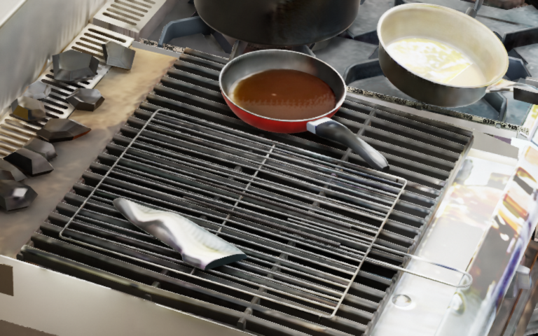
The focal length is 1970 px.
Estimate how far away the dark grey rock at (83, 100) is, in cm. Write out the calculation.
Real span ≈ 4.3 cm
Endpoints: (76, 109), (96, 88)
Span in the image = √((96 - 76)² + (109 - 88)²) = 29 px
Depth = focal length × real span / span in the image = 1970 × 4.3 / 29 = 292.1 cm
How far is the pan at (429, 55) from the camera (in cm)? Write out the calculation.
Real span ≈ 19.4 cm
Endpoints: (378, 55), (507, 55)
Span in the image = 507 - 378 = 129 px
Depth = focal length × real span / span in the image = 1970 × 19.4 / 129 = 296.3 cm
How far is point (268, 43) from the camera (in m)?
3.012
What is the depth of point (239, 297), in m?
2.543
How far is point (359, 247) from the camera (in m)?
2.634
